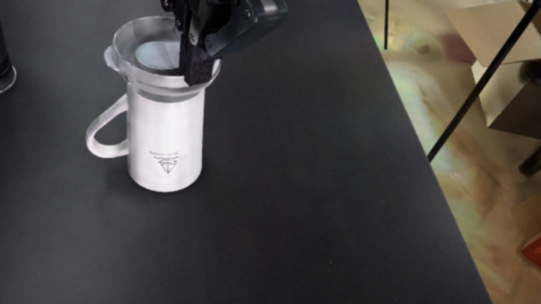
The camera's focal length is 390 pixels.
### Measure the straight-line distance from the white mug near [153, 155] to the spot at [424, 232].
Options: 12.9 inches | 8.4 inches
12.9 inches

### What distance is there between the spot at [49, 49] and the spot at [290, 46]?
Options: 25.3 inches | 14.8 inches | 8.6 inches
14.8 inches

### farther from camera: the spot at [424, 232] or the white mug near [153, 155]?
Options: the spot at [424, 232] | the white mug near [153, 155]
the spot at [424, 232]

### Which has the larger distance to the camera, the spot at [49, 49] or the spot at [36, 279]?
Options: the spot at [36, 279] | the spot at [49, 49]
the spot at [49, 49]

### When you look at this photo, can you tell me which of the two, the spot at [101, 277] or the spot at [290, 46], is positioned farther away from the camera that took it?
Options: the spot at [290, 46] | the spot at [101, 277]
the spot at [290, 46]

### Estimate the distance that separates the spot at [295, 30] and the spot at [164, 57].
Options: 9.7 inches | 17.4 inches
17.4 inches

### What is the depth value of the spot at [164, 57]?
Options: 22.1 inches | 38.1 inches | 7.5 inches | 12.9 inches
12.9 inches

